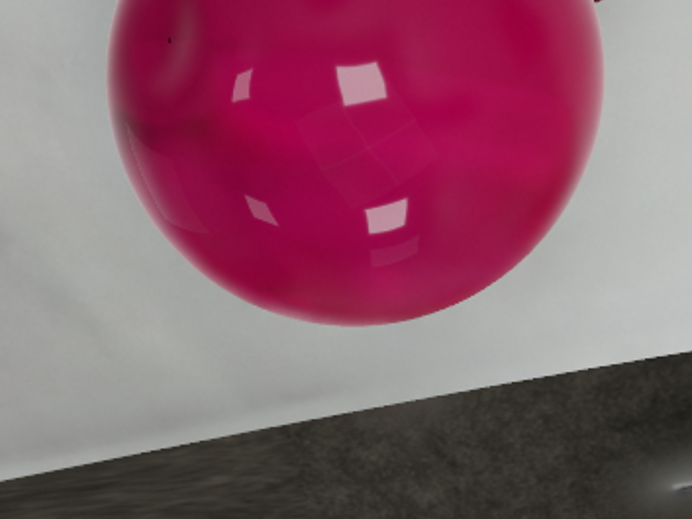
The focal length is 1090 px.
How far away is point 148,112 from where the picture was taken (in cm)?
15.1

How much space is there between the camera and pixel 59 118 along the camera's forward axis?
0.22m

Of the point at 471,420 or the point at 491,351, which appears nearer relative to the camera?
the point at 491,351

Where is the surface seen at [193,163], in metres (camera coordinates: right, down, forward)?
(-0.021, -0.013, 0.148)

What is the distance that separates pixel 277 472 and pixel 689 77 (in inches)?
44.51

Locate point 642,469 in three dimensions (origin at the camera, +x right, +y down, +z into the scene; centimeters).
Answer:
(34.8, 24.7, 128.7)

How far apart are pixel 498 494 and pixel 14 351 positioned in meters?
1.12

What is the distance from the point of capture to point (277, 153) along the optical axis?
0.14m

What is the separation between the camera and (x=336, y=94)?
0.454 ft

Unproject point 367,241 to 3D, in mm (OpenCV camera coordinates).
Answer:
(3, -2, 147)

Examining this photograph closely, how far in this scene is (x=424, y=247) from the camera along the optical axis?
0.15 m

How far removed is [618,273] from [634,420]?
3.446 feet

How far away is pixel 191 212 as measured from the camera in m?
0.15

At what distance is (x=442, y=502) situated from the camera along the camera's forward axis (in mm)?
1324

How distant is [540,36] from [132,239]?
122mm

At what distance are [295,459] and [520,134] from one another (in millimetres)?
1170

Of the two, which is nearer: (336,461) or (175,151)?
(175,151)

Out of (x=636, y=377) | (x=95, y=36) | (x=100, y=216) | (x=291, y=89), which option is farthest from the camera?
(x=636, y=377)

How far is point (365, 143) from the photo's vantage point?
140 millimetres

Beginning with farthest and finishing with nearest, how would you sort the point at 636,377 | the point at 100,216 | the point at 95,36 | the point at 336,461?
the point at 336,461
the point at 636,377
the point at 100,216
the point at 95,36

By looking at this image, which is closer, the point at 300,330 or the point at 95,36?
the point at 95,36

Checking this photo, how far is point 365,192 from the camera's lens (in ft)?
0.47

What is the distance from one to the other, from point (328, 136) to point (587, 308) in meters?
0.13
